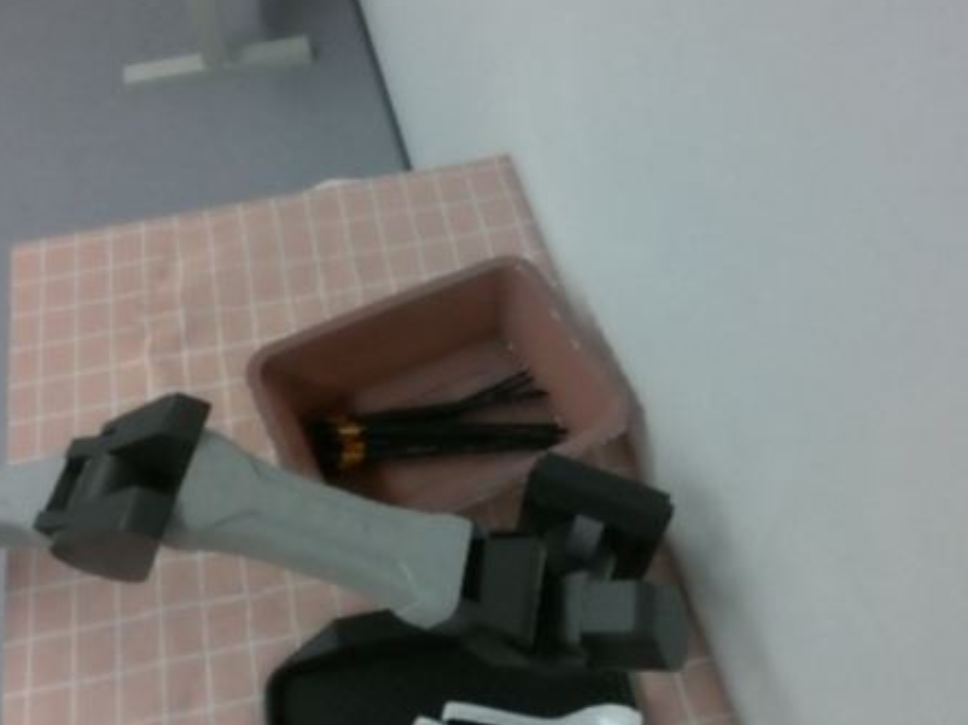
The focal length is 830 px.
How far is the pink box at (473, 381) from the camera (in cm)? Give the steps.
True span: about 30.3 cm
Endpoints: (278, 462), (586, 335)
Span in the image = sqrt((586 - 278)^2 + (462 - 335)^2) = 333 px
Distance from the camera = focal length * true span / span in the image = 830 * 30.3 / 333 = 75.5 cm
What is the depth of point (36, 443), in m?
0.841
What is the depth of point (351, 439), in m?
0.805
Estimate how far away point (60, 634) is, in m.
0.743
